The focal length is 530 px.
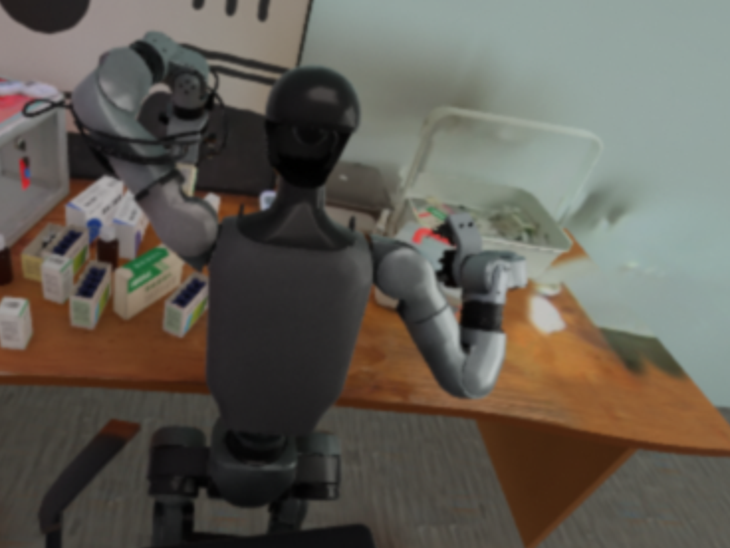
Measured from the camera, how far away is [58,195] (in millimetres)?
1096

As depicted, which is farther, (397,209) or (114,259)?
(397,209)

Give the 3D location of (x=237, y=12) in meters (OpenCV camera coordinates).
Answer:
(-0.275, -0.563, 1.092)

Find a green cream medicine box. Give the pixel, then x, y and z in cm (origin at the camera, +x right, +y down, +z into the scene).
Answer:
[151,271], at (-38.6, -0.4, 91.1)

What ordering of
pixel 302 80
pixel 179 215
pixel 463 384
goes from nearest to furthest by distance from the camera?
1. pixel 302 80
2. pixel 179 215
3. pixel 463 384

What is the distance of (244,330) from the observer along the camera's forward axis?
0.64 meters

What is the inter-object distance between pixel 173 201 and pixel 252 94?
2.255ft

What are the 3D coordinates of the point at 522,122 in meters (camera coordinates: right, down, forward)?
(0.357, -0.350, 1.272)

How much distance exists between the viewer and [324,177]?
66.2cm

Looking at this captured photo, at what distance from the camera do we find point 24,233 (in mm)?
992

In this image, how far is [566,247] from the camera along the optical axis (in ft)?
4.47

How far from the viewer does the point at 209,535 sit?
1368 mm

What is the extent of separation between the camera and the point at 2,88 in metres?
0.91

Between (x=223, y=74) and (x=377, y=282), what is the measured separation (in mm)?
741

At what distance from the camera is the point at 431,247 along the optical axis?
1.14m

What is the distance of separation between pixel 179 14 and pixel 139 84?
1.848ft

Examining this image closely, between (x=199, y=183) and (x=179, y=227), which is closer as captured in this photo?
(x=179, y=227)

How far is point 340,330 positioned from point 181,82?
1.350 feet
